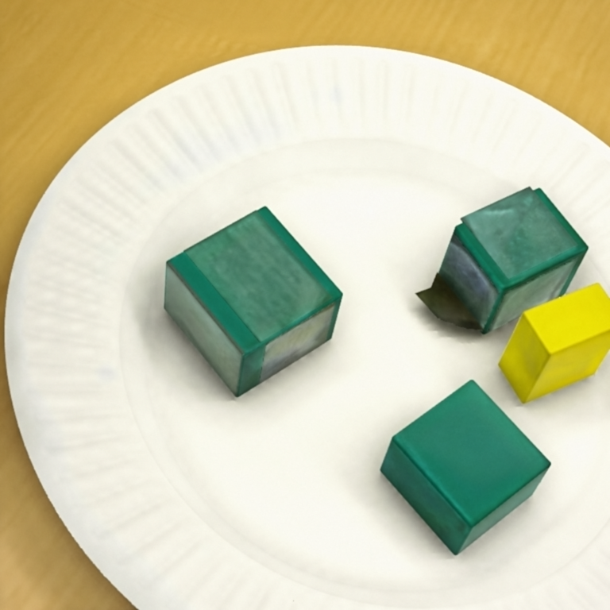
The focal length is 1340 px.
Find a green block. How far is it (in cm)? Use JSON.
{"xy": [504, 252], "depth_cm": 40.6}
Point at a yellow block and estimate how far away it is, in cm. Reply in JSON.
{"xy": [558, 345], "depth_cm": 38.6}
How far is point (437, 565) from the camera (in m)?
0.38
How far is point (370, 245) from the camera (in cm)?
43.7
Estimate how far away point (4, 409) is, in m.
0.39
